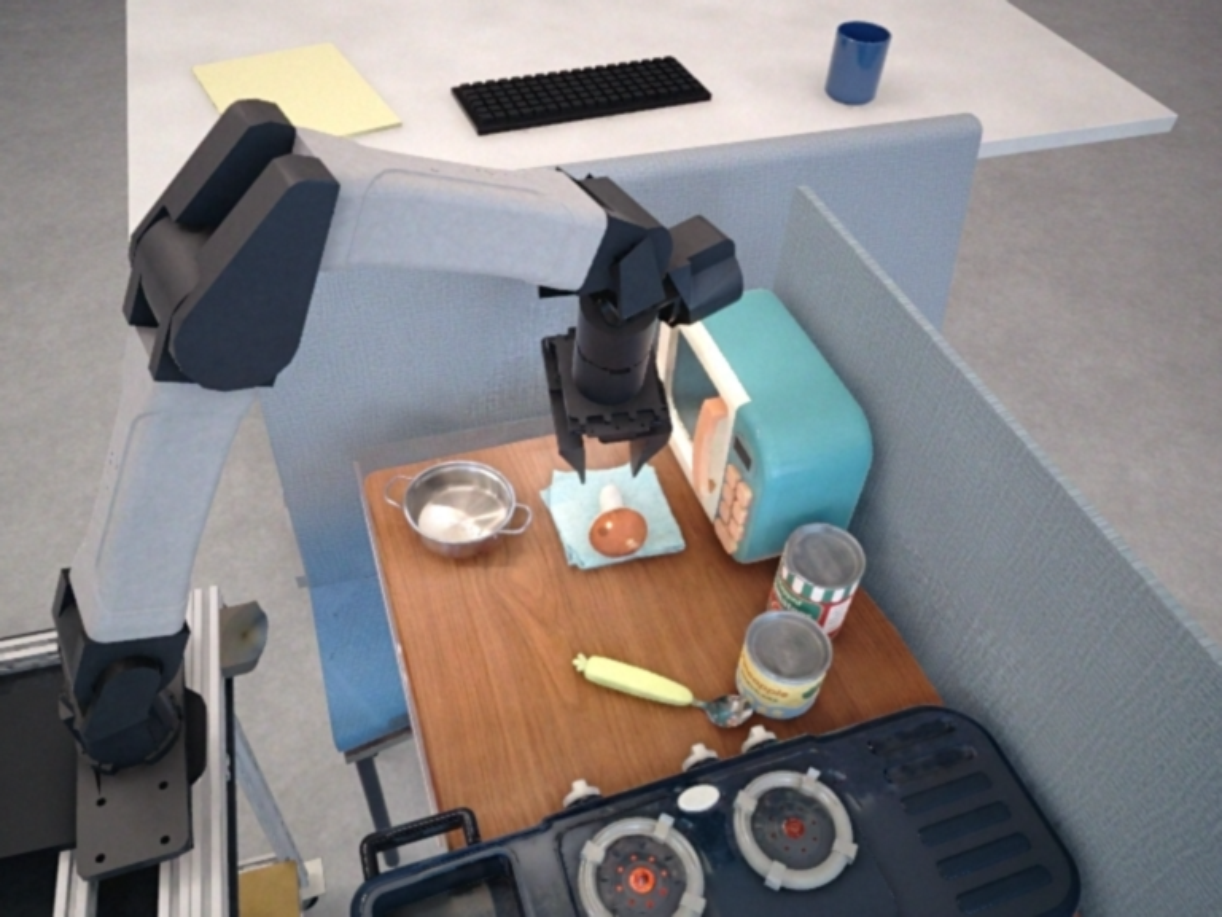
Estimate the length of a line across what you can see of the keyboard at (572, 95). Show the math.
Physical size ≈ 35.5 cm
Edge pixels: (461, 111), (697, 79)
Apparent size = √((697 − 461)² + (111 − 79)²) = 238 px
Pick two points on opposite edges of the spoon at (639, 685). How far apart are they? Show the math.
Physical size ≈ 14.0 cm
Edge pixels: (577, 668), (749, 715)
Apparent size = √((749 − 577)² + (715 − 668)²) = 178 px
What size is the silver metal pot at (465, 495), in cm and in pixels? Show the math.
Physical size ≈ 9.7 cm
Edge pixels: (415, 537), (499, 472)
Apparent size = √((499 − 415)² + (537 − 472)²) = 106 px
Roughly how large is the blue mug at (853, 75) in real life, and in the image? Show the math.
Physical size ≈ 12.2 cm
Edge pixels: (846, 104), (867, 22)
Apparent size = √((867 − 846)² + (104 − 22)²) = 85 px
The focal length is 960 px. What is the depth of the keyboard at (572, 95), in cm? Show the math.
Depth = focal length × physical size ÷ apparent size = 960 × 35.5 ÷ 238 = 143.2 cm
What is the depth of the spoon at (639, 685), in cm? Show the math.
Depth = focal length × physical size ÷ apparent size = 960 × 14.0 ÷ 178 = 75.5 cm
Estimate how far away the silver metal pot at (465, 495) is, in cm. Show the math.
Depth = focal length × physical size ÷ apparent size = 960 × 9.7 ÷ 106 = 87.8 cm
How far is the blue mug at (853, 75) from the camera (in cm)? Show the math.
Depth = focal length × physical size ÷ apparent size = 960 × 12.2 ÷ 85 = 137.8 cm
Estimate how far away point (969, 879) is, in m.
0.639
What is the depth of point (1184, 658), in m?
0.543
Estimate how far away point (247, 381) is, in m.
0.500
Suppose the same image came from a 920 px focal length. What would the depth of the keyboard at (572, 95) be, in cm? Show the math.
Depth = focal length × physical size ÷ apparent size = 920 × 35.5 ÷ 238 = 137.2 cm
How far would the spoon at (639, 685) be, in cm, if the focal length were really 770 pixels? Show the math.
Depth = focal length × physical size ÷ apparent size = 770 × 14.0 ÷ 178 = 60.6 cm
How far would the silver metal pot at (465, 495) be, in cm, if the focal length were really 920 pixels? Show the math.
Depth = focal length × physical size ÷ apparent size = 920 × 9.7 ÷ 106 = 84.2 cm
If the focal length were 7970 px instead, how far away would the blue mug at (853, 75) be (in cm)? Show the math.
Depth = focal length × physical size ÷ apparent size = 7970 × 12.2 ÷ 85 = 1143.9 cm
